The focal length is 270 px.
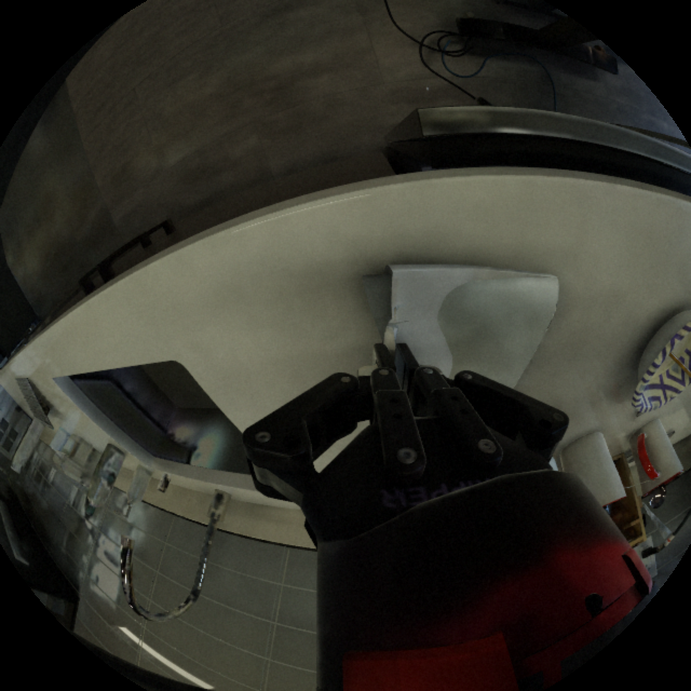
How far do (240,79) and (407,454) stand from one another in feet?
3.770

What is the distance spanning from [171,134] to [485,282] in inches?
49.25

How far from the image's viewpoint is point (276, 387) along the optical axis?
0.241m

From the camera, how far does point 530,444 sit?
3.31 inches

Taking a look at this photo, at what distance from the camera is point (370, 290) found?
155mm

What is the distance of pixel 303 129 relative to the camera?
0.722m

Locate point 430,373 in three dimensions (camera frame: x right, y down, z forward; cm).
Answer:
(3.9, 1.3, 12.3)

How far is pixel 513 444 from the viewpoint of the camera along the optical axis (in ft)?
0.262

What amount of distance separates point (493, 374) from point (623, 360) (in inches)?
6.49

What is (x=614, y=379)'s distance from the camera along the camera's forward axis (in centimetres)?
19.0

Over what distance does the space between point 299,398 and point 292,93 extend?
3.358 feet

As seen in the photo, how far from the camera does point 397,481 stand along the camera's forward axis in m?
0.067

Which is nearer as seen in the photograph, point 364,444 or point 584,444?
point 364,444

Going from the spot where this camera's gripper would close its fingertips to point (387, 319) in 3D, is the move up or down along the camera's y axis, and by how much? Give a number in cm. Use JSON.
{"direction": "up", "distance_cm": 2.4}

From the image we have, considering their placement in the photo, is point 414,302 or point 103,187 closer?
point 414,302

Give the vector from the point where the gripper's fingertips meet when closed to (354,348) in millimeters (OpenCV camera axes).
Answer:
(-20, -6, 28)

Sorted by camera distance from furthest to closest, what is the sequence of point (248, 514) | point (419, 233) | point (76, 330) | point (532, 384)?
point (248, 514) > point (76, 330) > point (532, 384) > point (419, 233)

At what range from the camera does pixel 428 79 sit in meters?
0.555

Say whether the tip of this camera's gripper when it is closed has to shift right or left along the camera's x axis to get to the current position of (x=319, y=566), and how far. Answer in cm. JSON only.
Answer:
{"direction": "left", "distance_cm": 3.3}

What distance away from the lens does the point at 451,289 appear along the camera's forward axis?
0.146 m

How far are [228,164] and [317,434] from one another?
3.596 ft

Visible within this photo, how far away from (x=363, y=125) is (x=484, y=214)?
0.875 metres

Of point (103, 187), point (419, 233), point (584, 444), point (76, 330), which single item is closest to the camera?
point (419, 233)

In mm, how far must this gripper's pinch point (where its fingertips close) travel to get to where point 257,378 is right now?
126

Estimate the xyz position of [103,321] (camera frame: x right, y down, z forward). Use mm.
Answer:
(-258, -26, 211)

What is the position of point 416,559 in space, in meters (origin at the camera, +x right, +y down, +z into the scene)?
(0.010, 0.032, 0.031)

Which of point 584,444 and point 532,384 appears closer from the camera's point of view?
point 532,384
